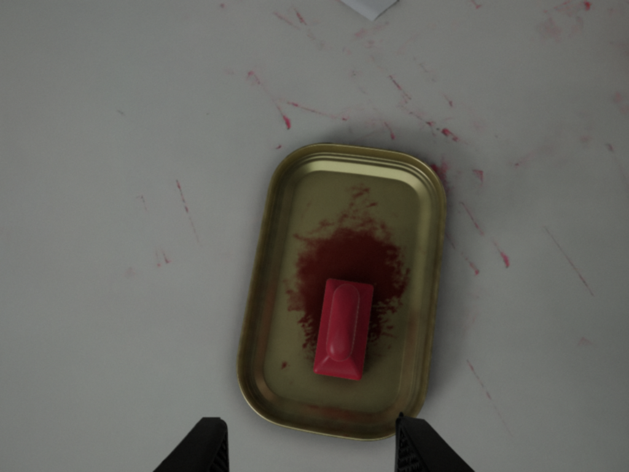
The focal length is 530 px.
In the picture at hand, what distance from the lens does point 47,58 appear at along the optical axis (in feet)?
0.972

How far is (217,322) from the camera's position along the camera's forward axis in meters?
0.254

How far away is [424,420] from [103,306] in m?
0.193

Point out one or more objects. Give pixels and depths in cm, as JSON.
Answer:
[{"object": "red stamp", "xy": [333, 354], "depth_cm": 19.5}]

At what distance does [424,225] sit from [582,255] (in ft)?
0.247

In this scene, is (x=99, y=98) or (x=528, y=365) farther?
(x=99, y=98)

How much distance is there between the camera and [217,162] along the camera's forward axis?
0.900ft

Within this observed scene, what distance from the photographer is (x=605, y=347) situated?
0.787 ft

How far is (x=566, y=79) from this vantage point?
0.273 metres

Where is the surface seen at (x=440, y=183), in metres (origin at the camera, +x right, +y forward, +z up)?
(0.060, 0.251, 0.025)

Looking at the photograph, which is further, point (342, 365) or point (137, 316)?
point (137, 316)

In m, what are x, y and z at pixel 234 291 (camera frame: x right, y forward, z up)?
(-0.039, 0.257, -0.027)

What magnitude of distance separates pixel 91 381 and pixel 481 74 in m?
0.248

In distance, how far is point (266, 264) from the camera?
0.255m

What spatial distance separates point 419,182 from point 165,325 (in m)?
0.142

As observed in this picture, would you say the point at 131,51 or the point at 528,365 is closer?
the point at 528,365

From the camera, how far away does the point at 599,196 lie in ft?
0.843

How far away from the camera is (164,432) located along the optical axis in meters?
0.244
